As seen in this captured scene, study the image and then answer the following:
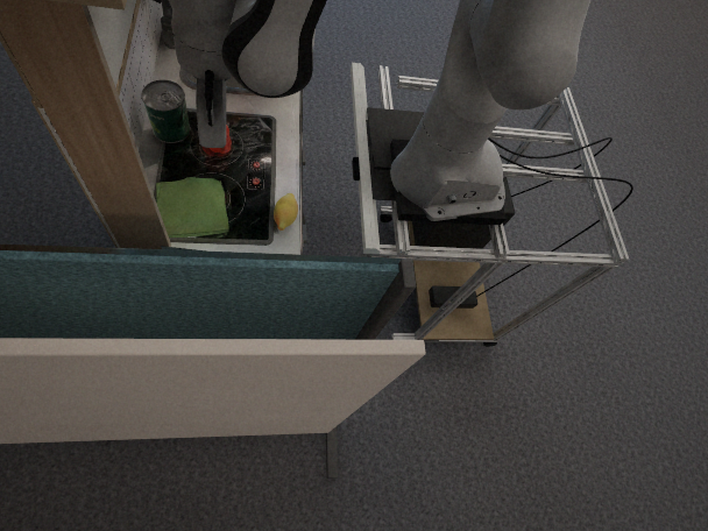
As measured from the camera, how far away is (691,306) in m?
1.682

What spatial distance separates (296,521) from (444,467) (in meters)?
0.422

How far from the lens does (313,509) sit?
116.5cm

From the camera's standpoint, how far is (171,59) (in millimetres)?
889

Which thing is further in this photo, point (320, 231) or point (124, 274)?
point (320, 231)

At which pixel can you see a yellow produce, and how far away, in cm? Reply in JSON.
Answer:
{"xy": [288, 205], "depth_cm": 74.8}

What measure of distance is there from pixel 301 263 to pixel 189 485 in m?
0.831

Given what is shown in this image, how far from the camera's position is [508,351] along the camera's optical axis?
1.464 meters

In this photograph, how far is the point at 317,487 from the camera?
3.899ft

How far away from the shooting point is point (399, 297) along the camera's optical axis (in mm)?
649

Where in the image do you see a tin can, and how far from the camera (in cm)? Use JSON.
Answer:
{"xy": [154, 96], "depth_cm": 74.2}

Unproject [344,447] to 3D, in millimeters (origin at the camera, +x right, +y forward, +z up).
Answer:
(-27, 1243, -496)

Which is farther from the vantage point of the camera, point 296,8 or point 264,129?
point 264,129

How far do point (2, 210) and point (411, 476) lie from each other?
1.415m

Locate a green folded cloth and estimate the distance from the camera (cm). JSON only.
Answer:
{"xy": [186, 199], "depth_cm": 73.8}

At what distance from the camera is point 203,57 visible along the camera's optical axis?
0.578m

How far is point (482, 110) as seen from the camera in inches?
25.65

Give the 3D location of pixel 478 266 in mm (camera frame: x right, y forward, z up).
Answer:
(399, 1478, -2)

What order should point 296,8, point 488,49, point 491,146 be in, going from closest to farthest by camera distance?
point 296,8, point 488,49, point 491,146

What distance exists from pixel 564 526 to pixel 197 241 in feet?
4.077
